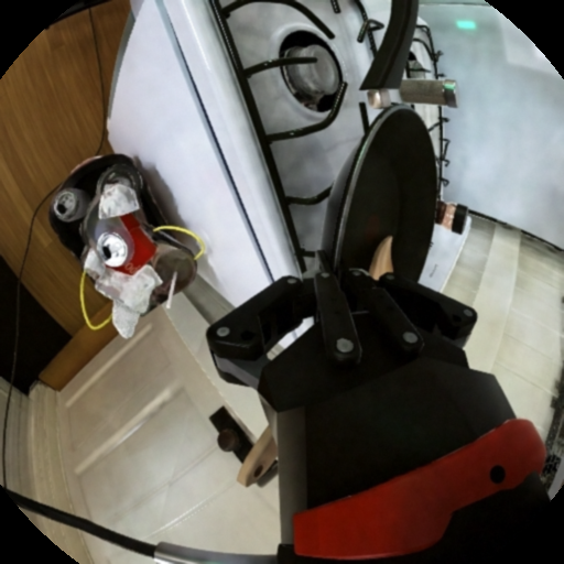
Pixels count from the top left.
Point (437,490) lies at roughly 0.8 in from the camera.
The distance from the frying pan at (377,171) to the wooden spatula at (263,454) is 10.2 in.
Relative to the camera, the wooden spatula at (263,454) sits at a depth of 3.5 in.
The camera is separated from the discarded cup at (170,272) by 15.7 in.
